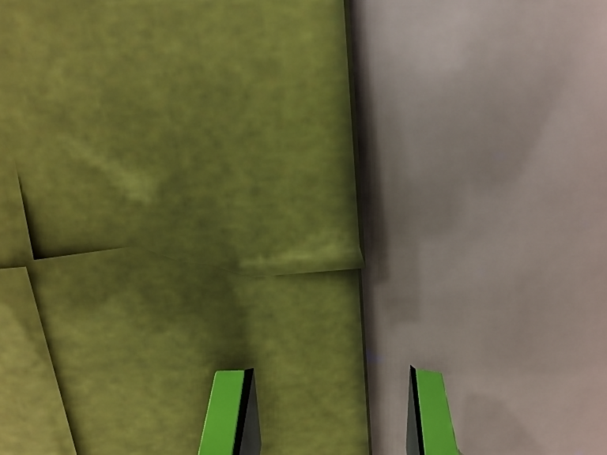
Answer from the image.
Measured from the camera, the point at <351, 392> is 177 mm away.
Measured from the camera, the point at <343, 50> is 142 mm away.
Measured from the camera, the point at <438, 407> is 139 mm away.
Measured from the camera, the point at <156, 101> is 145 mm away.
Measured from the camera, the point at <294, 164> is 150 mm away.
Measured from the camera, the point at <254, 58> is 142 mm away.
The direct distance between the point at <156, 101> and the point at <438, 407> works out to 85 mm.
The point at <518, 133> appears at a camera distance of 155 mm.
